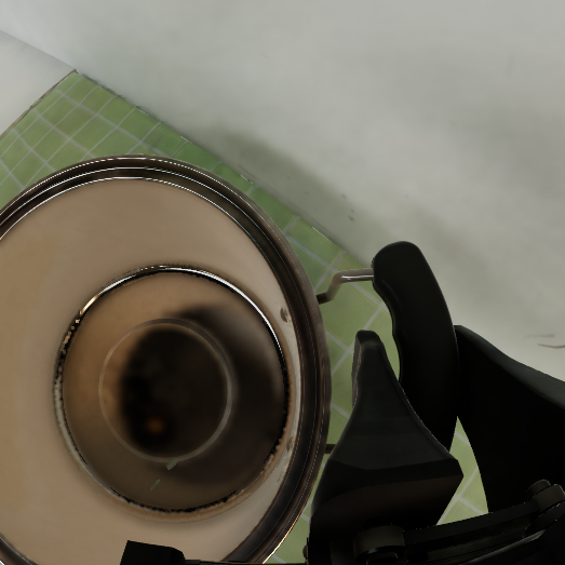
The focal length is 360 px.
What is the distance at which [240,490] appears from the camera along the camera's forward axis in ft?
0.724

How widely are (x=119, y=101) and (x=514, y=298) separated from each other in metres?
0.432

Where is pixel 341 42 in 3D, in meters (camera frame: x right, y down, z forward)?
(0.025, -0.102, 0.126)

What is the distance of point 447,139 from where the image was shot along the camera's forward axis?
13.0 cm

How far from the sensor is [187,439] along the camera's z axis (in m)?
0.234

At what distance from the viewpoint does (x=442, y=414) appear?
95 millimetres

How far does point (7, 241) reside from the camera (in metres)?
0.167

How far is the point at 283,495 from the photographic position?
0.384ft

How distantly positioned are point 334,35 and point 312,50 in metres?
0.018

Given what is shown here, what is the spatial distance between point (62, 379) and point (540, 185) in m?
0.339

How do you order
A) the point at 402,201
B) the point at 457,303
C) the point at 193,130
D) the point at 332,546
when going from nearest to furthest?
1. the point at 332,546
2. the point at 402,201
3. the point at 457,303
4. the point at 193,130

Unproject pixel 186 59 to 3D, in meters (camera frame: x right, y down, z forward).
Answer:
(-0.068, -0.161, 0.215)

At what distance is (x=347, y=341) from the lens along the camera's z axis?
257 mm

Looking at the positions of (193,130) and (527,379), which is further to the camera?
(193,130)

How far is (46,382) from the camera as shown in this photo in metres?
0.238

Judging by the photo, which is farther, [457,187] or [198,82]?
[198,82]

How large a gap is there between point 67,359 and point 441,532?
298mm
